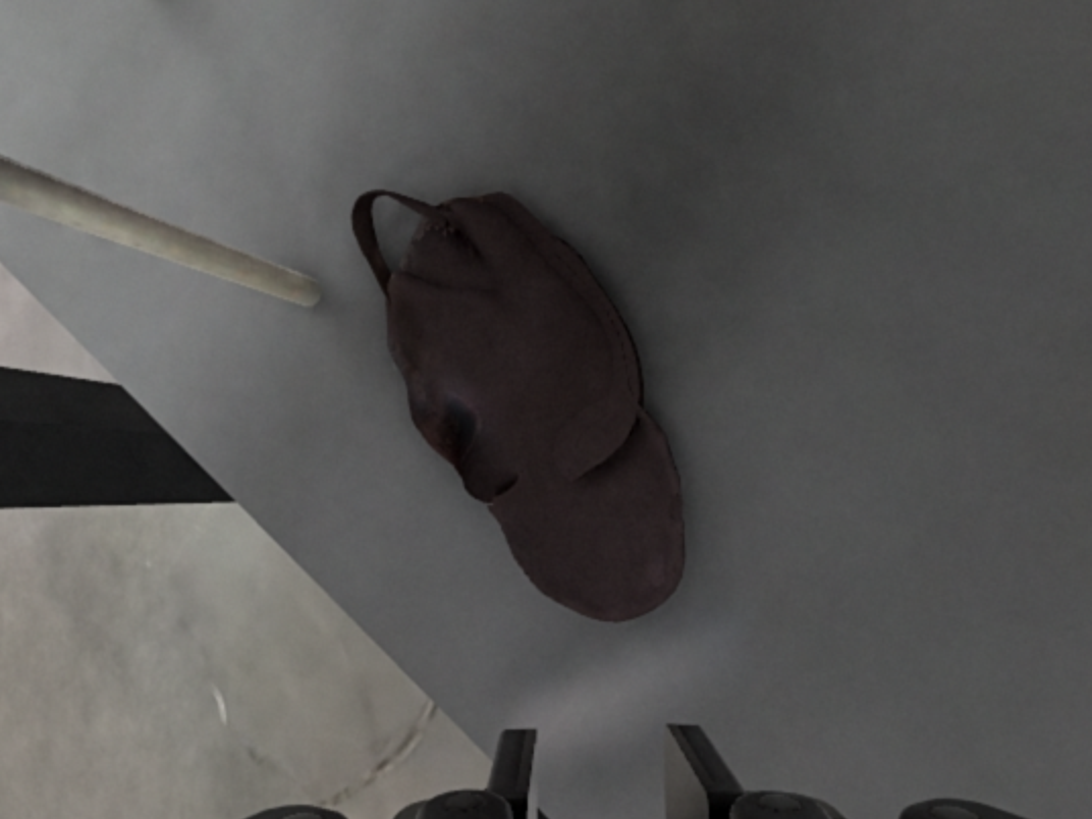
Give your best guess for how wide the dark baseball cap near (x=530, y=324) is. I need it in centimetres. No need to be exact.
I'd say 15cm.
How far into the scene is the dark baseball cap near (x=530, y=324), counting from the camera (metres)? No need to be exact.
0.39m.
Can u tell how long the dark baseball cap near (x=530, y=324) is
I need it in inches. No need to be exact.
Best guess, 11in.
